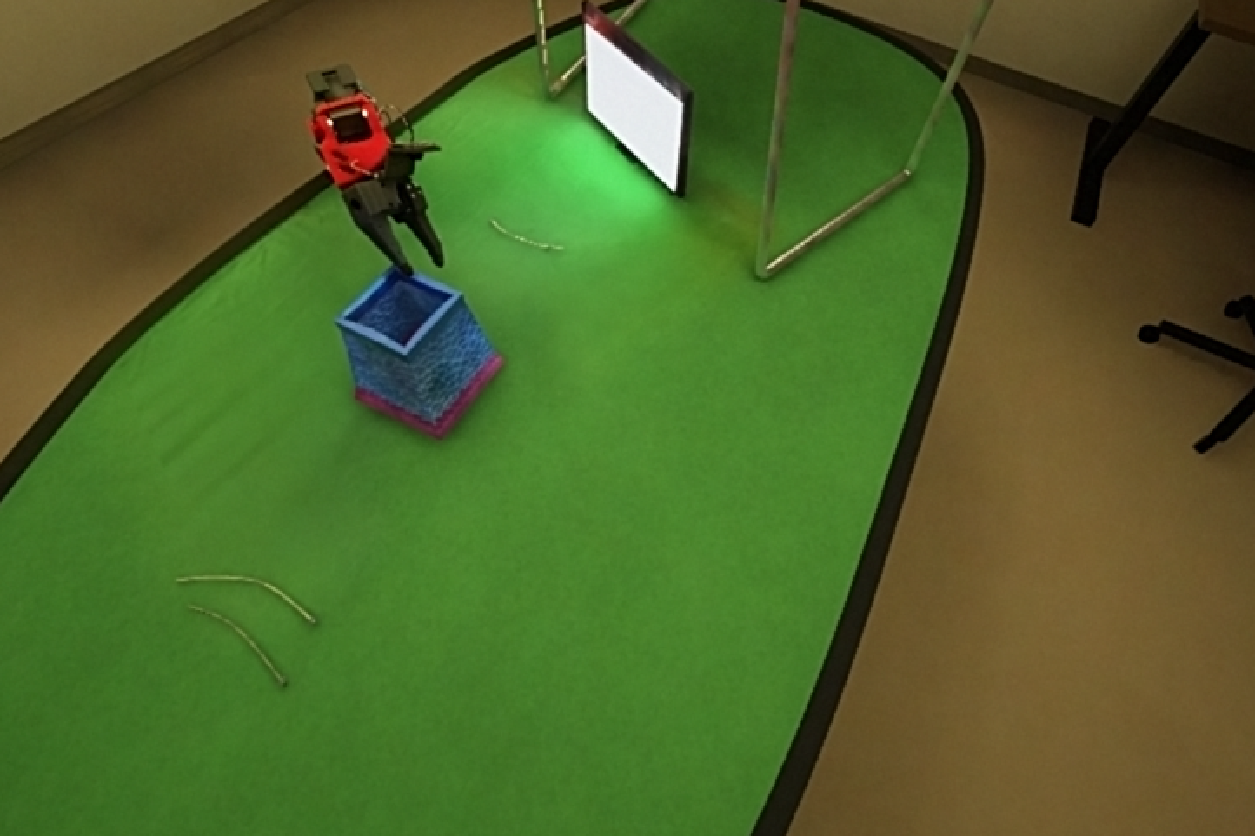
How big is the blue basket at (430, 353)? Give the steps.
True size ≈ 18.2 cm
Opposite edges: (353, 301), (474, 398)
Size in pixels = √((474 − 353)² + (398 − 301)²) = 155 px
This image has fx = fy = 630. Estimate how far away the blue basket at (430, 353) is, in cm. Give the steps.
Depth = focal length × true size ÷ size in pixels = 630 × 18.2 ÷ 155 = 74.0 cm
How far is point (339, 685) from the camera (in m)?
0.600
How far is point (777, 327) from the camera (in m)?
0.893
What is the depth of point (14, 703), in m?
0.568
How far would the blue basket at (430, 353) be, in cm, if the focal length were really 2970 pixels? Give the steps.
Depth = focal length × true size ÷ size in pixels = 2970 × 18.2 ÷ 155 = 348.7 cm
